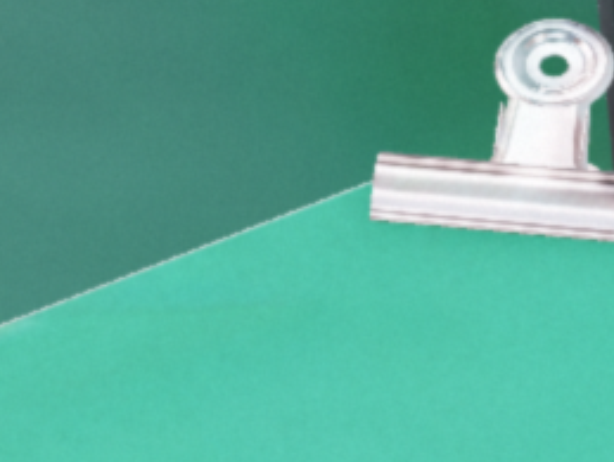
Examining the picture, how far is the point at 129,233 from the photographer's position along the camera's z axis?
1631 millimetres

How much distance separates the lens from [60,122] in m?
1.708

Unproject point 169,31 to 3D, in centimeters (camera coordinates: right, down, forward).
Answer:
(-8.8, -12.8, 176.7)

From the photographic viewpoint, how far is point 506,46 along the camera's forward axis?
0.668 metres

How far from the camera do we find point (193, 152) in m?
1.680

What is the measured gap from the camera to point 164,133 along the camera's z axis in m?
1.695

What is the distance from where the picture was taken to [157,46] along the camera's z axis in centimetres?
175.7

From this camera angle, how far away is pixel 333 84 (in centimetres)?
172.0

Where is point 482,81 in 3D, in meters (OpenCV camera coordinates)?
(0.109, -0.093, 1.714)

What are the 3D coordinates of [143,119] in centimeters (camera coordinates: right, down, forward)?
(-10.1, -6.9, 170.5)

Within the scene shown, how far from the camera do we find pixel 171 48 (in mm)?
1755

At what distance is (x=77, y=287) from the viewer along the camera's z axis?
1599mm
